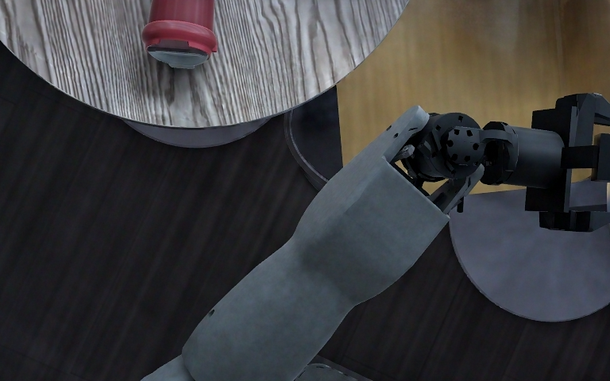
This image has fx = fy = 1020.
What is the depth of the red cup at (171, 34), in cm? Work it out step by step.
Physical size ≈ 8.3 cm
Endpoints: (141, 34), (215, 34)
Size in pixels = 215 - 141 = 74 px
Depth = focal length · physical size / size in pixels = 1020 · 8.3 / 74 = 114.4 cm
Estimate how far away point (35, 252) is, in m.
2.219
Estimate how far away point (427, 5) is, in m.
1.562
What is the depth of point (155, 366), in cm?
223.9
